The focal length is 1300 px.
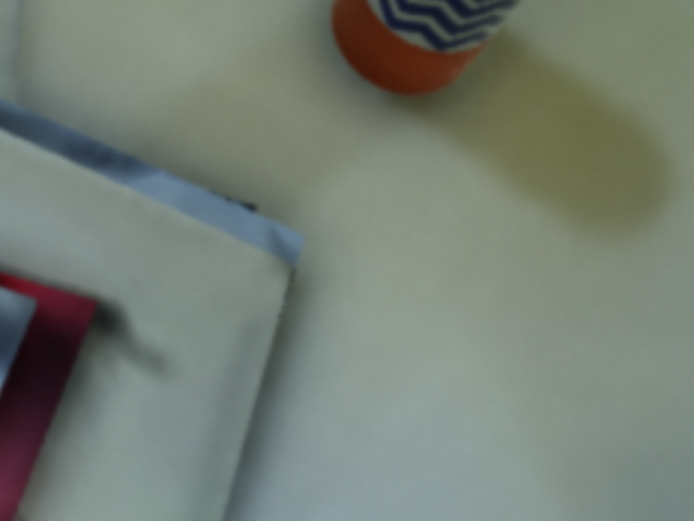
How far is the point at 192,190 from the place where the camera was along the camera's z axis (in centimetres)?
19.9

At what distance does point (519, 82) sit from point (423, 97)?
19mm

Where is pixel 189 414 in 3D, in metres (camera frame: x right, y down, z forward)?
(-0.023, 0.023, 0.190)

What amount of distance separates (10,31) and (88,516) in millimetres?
80

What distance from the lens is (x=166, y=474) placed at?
18.8cm

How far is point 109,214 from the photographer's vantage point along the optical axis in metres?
0.192

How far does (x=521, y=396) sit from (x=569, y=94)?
0.059 m

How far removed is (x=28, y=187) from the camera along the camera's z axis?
18.9 centimetres

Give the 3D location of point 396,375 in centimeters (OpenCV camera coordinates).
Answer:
(0.8, 1.9, 21.2)

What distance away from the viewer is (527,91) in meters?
0.239

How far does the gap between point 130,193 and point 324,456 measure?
5.1 centimetres

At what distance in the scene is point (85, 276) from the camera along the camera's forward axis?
19.0 centimetres

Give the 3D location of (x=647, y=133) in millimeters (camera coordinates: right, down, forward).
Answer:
(55, -23, 244)

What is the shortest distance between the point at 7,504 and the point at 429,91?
103 mm

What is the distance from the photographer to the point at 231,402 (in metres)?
0.192

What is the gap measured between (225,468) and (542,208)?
0.078 metres

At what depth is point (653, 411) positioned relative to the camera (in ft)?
0.738

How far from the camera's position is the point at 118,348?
7.44 inches
